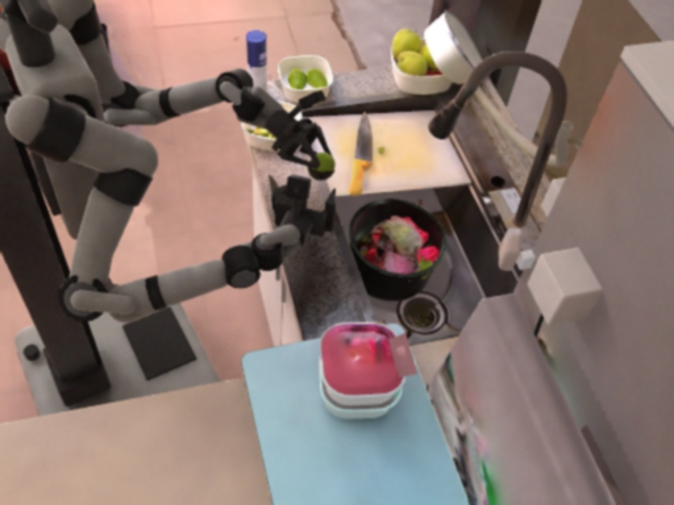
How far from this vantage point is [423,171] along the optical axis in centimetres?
182.8

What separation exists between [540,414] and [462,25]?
1243 mm

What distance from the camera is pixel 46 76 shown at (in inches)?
49.68

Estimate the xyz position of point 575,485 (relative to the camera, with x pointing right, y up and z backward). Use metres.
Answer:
(0.313, -0.307, -0.981)

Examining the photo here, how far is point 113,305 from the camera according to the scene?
1321 mm

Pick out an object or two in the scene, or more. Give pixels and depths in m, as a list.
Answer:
- yellow-green fruit [410,62]: 1.880 m
- white fruit tub [425,82]: 1.911 m
- black pot [383,209]: 1.839 m
- white cutting board [406,157]: 1.850 m

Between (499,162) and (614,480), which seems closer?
(614,480)

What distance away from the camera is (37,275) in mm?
1617

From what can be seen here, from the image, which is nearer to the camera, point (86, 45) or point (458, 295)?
point (86, 45)

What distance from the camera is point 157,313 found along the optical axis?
2201mm

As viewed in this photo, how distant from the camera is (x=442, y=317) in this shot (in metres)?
1.81

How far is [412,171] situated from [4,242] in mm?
927

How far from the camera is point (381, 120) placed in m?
1.92

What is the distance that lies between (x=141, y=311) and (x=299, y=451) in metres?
0.39

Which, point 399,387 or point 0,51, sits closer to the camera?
point 399,387

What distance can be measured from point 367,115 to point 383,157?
0.15 meters

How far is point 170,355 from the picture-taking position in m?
2.12

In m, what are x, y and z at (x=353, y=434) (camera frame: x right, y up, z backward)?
(0.027, -0.299, -1.227)
